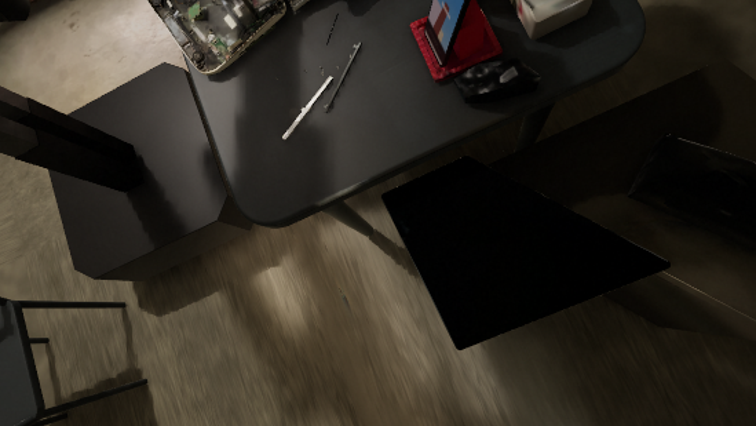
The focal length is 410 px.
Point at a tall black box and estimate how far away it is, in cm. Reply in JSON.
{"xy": [477, 217], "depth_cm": 73.4}
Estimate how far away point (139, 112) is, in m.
1.416
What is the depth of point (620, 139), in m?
0.817
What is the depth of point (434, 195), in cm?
75.3
